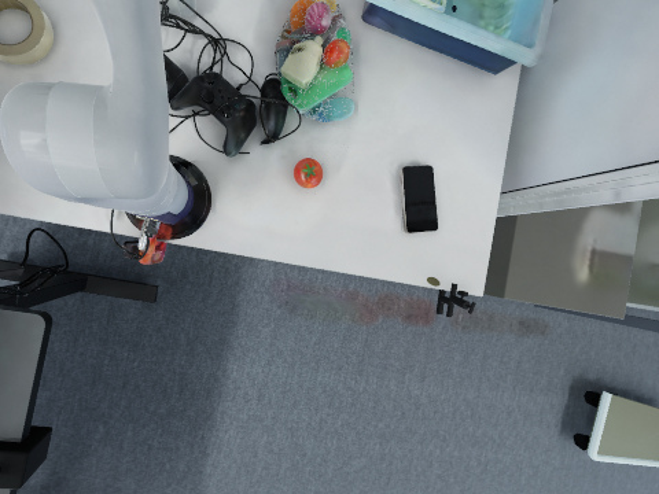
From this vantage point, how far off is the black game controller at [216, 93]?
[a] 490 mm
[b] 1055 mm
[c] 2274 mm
[a]
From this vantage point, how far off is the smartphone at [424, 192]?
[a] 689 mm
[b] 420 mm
[a]
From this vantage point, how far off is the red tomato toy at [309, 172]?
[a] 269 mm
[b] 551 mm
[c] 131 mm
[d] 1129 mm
[b]
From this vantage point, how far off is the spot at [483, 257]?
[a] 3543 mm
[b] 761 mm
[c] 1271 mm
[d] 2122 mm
[b]
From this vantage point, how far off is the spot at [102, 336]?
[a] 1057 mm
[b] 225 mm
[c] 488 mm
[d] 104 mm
[a]
